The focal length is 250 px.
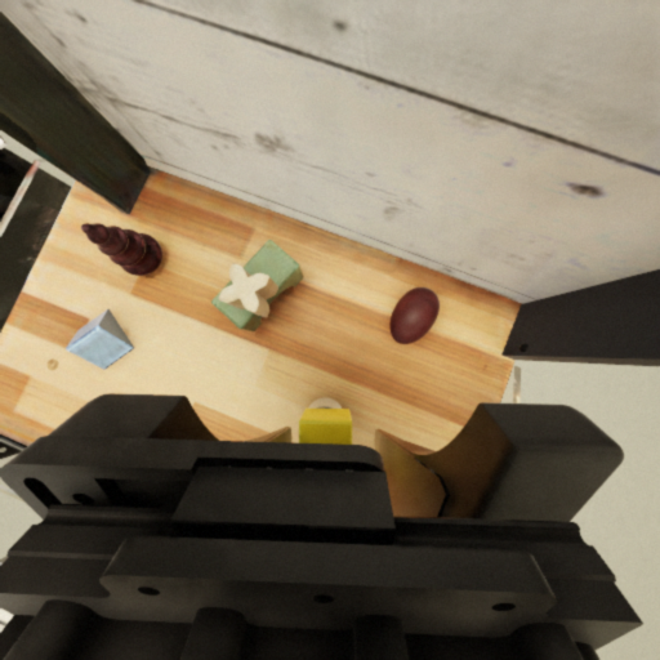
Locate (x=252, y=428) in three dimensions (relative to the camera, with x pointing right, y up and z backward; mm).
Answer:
(-61, -77, -193)

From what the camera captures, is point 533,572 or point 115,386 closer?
point 533,572

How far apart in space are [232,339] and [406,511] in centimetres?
16.2

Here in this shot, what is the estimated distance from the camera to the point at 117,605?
3.1cm

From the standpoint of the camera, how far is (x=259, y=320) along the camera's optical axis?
0.189m

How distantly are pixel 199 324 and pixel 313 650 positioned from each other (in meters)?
0.204

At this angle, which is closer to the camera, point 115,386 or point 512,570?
point 512,570

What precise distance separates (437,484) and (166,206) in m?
0.264

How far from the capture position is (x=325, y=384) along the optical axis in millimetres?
195

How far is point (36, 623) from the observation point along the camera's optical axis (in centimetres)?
2.9

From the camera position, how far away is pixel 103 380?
0.199 metres

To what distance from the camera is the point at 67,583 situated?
0.102ft

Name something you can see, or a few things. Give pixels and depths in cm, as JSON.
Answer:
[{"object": "dark red egg", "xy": [410, 325], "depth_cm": 18.3}, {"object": "dark red tiered tree", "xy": [139, 257], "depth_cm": 18.5}, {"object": "blue-grey triangular block", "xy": [99, 343], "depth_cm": 18.8}]

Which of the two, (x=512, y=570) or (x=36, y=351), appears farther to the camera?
(x=36, y=351)

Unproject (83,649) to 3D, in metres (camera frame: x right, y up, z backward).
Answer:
(-0.031, -0.040, -0.031)

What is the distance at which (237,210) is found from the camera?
20.9 centimetres

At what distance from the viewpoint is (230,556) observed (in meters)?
0.028

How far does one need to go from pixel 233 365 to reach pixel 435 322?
16.3 centimetres
